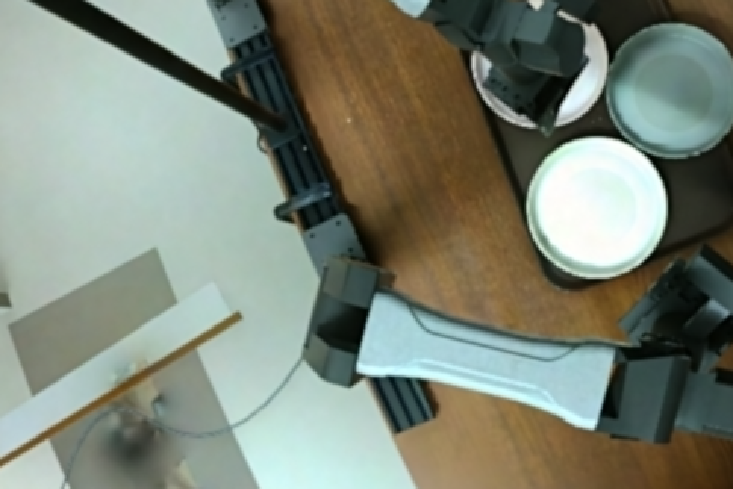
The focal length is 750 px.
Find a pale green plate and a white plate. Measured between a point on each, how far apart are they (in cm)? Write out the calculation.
Pale green plate: at (656, 105), depth ≈ 99.9 cm
White plate: at (601, 230), depth ≈ 98.3 cm
Difference across the image ≈ 18.7 cm
Depth difference = 99.9 - 98.3 = 1.6 cm
Straight-line distance = sqrt(difference across the image^2 + depth difference^2) = sqrt(18.7^2 + 1.6^2) = 18.8 cm
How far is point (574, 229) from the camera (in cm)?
98.8
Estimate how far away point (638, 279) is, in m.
0.973
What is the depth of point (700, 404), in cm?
54.6
